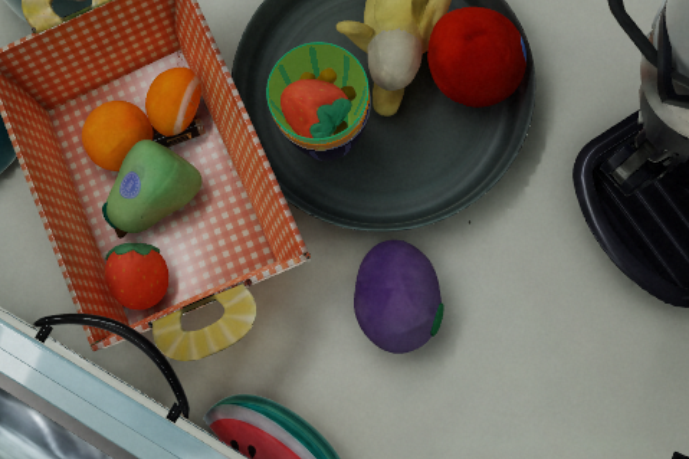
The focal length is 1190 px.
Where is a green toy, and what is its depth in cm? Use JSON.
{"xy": [135, 197], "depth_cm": 95.7}
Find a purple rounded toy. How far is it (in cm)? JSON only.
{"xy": [412, 301], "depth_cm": 90.6}
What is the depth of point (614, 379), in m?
0.935
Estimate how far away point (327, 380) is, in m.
0.962
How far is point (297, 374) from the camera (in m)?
0.966
